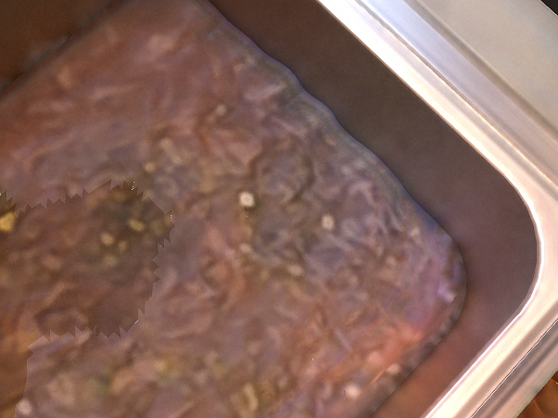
Between the surface at 523,297 and the surface at 480,284, the one that lies farther from the camera is the surface at 480,284.
The surface at 312,341 has a depth from the camera of 18 inches.
The distance from the camera to the surface at 507,310 is 16 inches.
From the viewpoint of this photo, the surface at 189,291 is 18 inches away.
Along the camera's viewing axis, the surface at 478,310 is 18 inches out.
Looking through the camera, the surface at 510,99 is about 16 inches away.
